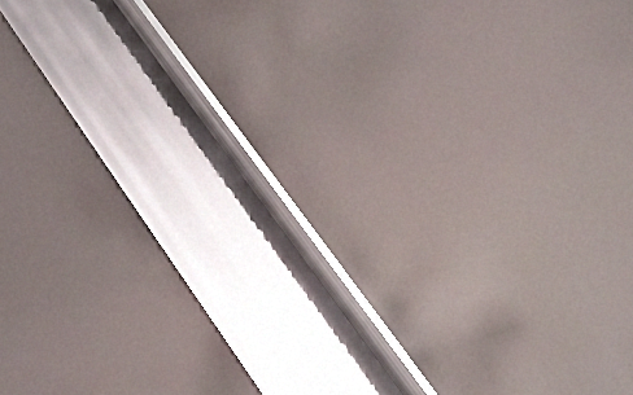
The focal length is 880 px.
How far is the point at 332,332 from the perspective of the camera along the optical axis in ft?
0.480

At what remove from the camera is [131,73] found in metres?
0.157

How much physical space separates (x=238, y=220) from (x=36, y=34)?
0.051m

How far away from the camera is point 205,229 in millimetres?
150

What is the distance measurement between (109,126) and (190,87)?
1.8 centimetres

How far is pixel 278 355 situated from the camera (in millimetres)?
144

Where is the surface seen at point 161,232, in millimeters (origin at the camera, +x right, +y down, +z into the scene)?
(-26, 6, 149)

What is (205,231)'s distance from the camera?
15.0cm

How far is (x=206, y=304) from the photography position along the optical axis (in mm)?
146

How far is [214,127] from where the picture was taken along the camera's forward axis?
0.487 feet

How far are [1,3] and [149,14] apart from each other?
3.5 centimetres

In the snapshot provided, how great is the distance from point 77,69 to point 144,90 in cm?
1.3

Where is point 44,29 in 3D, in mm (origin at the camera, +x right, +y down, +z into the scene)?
(-50, -31, 158)

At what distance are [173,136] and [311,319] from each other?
1.57 inches

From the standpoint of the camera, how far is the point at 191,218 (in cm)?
15.0

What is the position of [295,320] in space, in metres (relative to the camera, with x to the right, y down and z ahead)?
(-0.004, 0.020, 0.146)

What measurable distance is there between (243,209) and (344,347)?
0.094ft

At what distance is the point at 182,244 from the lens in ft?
0.487
